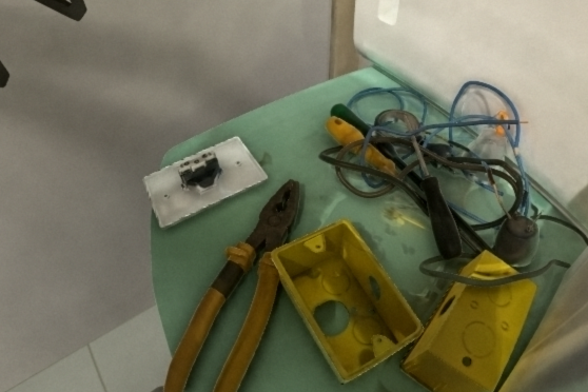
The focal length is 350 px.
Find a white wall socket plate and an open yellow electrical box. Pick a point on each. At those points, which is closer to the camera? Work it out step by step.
White wall socket plate: pixel (224, 168), depth ≈ 36.2 cm
Open yellow electrical box: pixel (320, 268), depth ≈ 29.3 cm
Depths: 29.3 < 36.2
Closer: open yellow electrical box
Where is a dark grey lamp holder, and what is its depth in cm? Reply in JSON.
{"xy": [520, 245], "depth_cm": 26.8}
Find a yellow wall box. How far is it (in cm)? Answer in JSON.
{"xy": [493, 314], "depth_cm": 21.9}
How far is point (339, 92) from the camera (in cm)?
44.7
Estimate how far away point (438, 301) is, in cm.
27.4
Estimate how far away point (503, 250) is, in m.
0.28
